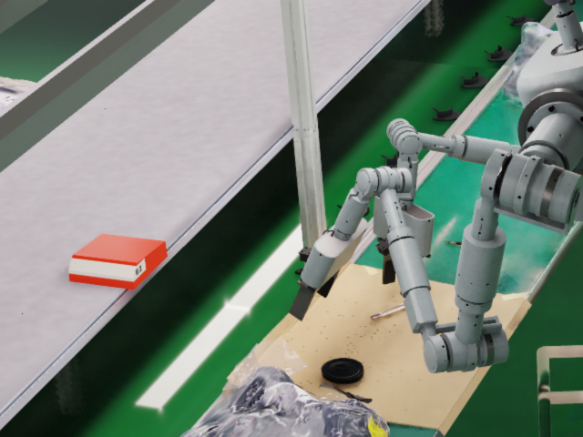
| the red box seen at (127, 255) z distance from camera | 12.1 feet |
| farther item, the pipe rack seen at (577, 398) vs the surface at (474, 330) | The pipe rack seen at (577, 398) |
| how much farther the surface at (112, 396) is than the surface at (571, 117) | 1.9 feet |
